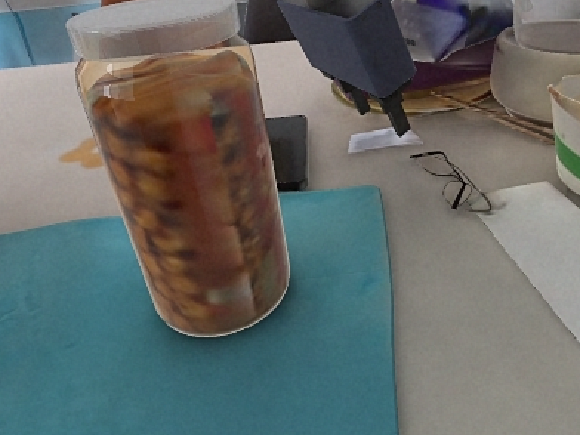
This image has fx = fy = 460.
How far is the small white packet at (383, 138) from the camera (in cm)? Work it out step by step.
Real size: about 7.9 cm
Edge pixels: (349, 143), (415, 134)
Size in pixels = sqrt((415 - 349)^2 + (143 - 134)^2) = 67 px
Distance from the camera = focal length * real size / size in pixels = 460 * 7.9 / 67 = 54.2 cm
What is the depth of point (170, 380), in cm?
28.3
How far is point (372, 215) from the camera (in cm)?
41.7
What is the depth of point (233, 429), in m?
0.25
